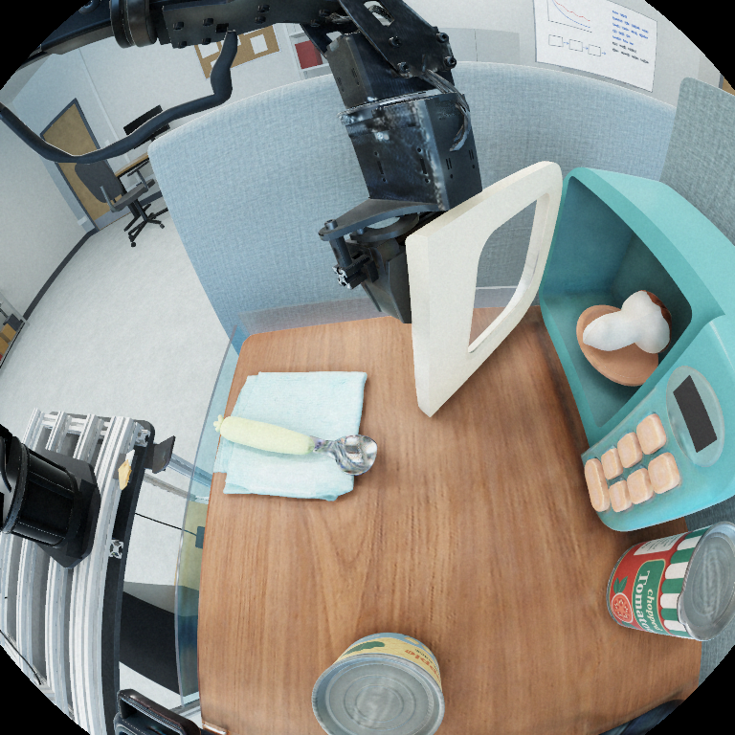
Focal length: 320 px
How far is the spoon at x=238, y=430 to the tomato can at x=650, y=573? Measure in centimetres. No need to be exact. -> Straight line: 30 cm.
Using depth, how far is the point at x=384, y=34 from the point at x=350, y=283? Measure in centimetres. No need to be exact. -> About 11 cm apart.
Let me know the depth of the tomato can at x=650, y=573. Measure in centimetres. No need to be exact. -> About 10 cm from the camera.
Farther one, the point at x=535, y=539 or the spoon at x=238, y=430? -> The spoon at x=238, y=430 sits farther back.
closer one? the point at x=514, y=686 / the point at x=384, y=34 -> Looks like the point at x=384, y=34.
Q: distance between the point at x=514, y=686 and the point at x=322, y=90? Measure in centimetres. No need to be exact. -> Roughly 49 cm in a straight line.
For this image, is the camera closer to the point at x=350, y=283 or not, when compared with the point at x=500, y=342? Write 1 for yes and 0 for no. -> 1
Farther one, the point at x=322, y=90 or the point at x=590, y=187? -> My answer is the point at x=322, y=90.
